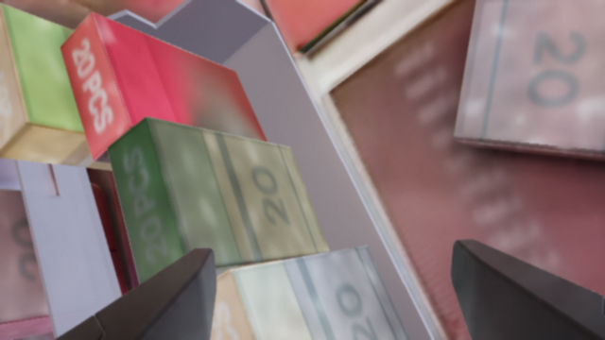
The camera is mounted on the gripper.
Along the camera's viewing axis, the point at (276,244) is 18.6 cm out.
From where the picture was taken, the point at (47,35) is about 19.0 cm away.
The vector from the point at (553,111) to the point at (276,244) has a length of 10.9 cm.
The straight-line distance between the point at (282,0) and the point at (143,112) is 11.8 cm.
The point at (553,111) sits 16.5 cm from the camera.
From where the picture was taken, the point at (282,0) is about 25.8 cm away.
As far as I can tell, the point at (531,89) is 17.0 cm from the camera.
The point at (143,112) has a depth from the camera of 17.4 cm.
